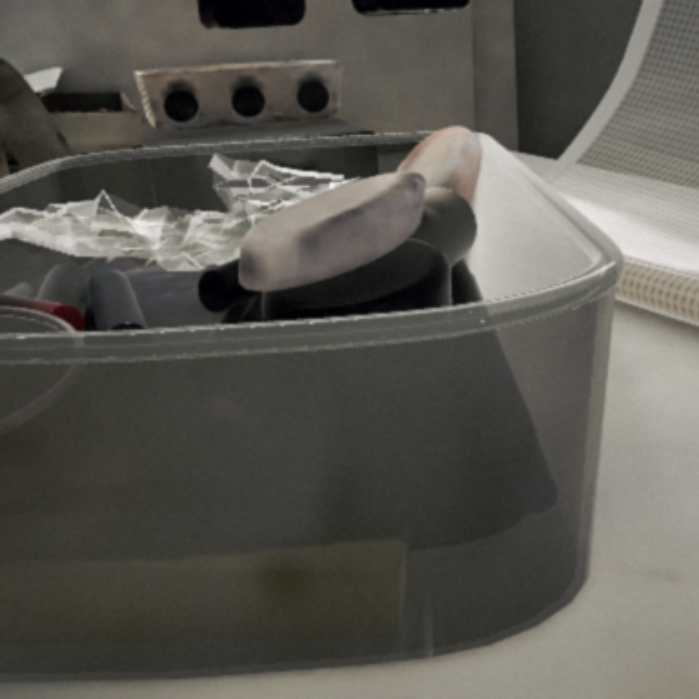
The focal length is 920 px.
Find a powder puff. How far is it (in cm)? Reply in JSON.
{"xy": [315, 222], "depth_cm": 16.7}
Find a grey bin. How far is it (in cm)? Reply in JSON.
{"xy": [324, 446], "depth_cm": 11.0}
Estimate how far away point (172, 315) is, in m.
0.23
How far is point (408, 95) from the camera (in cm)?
63.5
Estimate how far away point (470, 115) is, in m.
0.65
